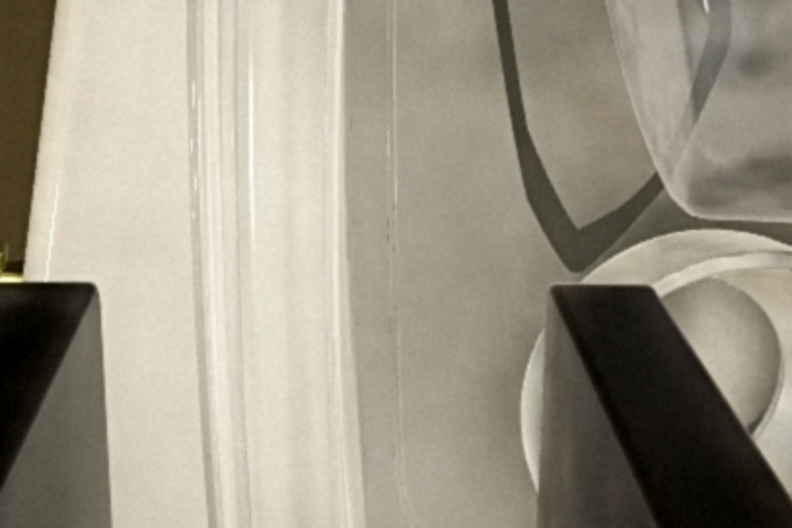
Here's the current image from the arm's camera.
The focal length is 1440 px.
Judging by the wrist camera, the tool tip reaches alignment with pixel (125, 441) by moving down.
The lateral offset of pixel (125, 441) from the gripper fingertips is 2 centimeters to the left.
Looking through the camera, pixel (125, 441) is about 18 centimeters away.
